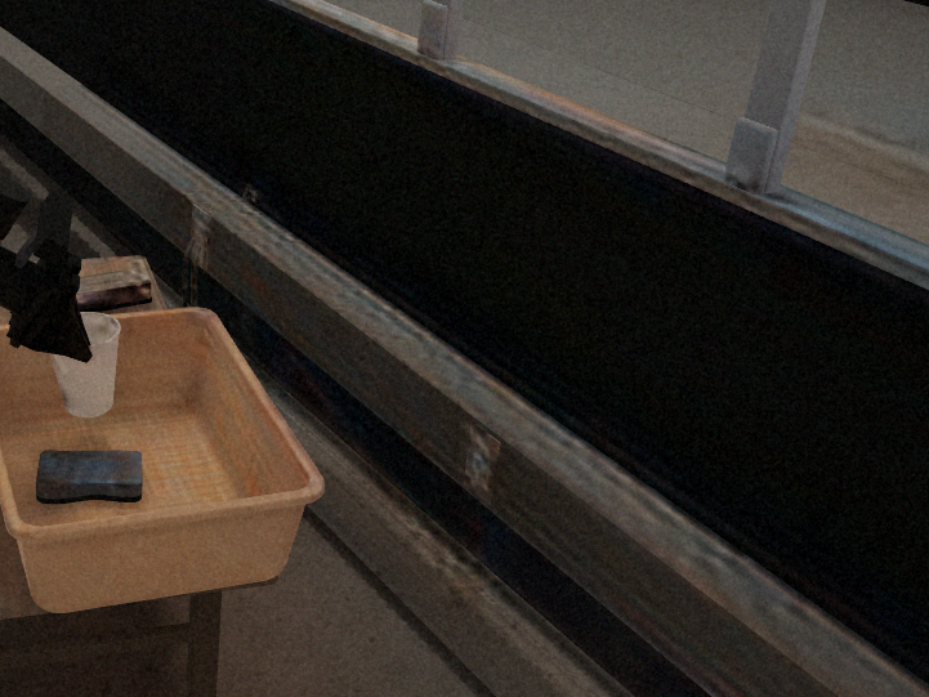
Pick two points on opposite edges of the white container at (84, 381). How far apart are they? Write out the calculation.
Physical span ≈ 7.2 cm
Opposite edges: (51, 360), (115, 367)
Span in the image = √((115 − 51)² + (367 − 360)²) = 64 px
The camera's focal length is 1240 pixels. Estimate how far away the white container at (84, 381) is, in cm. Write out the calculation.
Distance from the camera = focal length × physical span / span in the image = 1240 × 7.2 / 64 = 139.5 cm
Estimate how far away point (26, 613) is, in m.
1.211
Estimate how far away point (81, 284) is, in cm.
178.0
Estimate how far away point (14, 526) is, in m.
1.114
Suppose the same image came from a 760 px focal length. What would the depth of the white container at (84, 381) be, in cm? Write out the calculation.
Distance from the camera = focal length × physical span / span in the image = 760 × 7.2 / 64 = 85.5 cm
